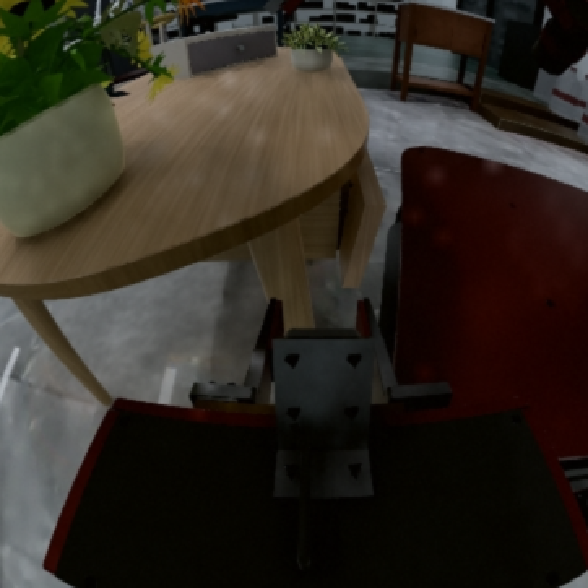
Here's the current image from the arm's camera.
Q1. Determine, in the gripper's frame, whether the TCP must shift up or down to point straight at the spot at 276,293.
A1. down

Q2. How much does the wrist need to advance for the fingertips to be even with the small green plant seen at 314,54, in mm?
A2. 356 mm

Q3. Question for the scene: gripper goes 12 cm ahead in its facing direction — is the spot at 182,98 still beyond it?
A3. yes

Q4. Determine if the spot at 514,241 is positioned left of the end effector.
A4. no

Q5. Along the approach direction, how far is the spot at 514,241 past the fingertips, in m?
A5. 0.178 m

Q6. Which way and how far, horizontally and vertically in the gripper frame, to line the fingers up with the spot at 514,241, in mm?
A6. right: 255 mm; down: 18 mm

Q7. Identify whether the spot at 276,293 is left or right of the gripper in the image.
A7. left

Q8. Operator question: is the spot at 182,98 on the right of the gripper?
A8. no

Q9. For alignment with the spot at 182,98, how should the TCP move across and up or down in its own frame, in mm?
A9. left: 180 mm; up: 152 mm

